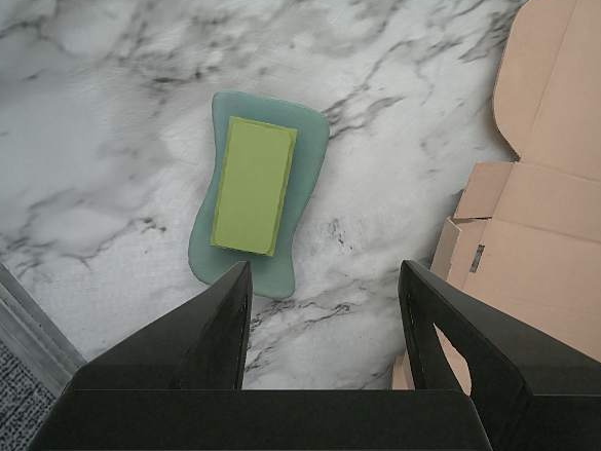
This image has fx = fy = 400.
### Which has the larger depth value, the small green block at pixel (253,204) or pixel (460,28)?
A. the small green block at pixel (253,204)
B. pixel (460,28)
B. pixel (460,28)

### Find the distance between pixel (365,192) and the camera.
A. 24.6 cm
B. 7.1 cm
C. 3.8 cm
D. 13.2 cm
A. 24.6 cm

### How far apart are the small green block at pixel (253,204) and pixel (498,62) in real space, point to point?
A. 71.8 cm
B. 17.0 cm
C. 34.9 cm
B. 17.0 cm

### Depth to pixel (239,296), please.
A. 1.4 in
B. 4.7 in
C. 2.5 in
B. 4.7 in

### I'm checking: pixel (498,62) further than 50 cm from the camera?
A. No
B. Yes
A. No

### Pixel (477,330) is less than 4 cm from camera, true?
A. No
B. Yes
A. No

